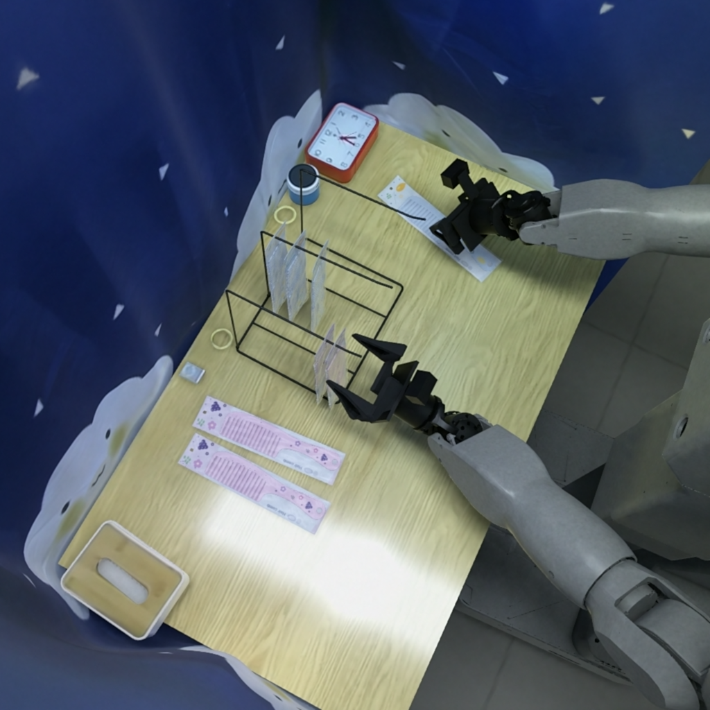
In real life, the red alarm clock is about 0.15 m long.
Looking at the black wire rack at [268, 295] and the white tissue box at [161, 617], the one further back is the black wire rack.
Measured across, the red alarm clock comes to 0.10 m.
